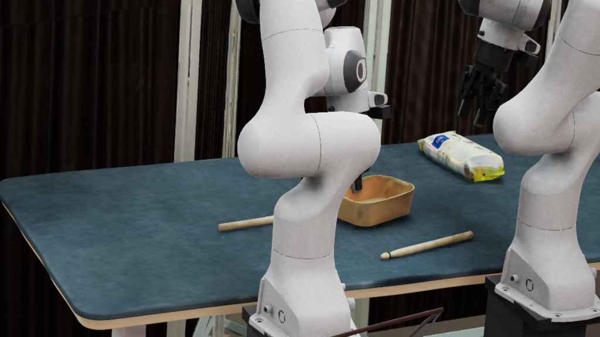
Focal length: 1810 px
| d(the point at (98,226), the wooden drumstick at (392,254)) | 0.60 m |
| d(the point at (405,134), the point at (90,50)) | 0.78 m |
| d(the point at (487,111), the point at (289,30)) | 0.69 m |
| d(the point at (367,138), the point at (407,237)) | 0.59 m |
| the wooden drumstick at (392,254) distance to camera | 3.58 m |
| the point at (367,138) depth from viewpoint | 3.14 m |
